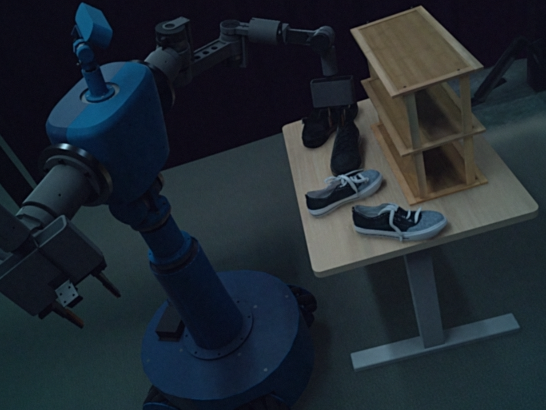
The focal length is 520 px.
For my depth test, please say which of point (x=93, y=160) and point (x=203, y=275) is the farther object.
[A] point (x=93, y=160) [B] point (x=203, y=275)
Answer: B
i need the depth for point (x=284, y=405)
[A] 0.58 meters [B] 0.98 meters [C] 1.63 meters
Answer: C
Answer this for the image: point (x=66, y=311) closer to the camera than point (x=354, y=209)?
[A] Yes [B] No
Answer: A
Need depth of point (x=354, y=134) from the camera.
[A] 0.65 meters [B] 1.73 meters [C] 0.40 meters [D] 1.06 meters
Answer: B
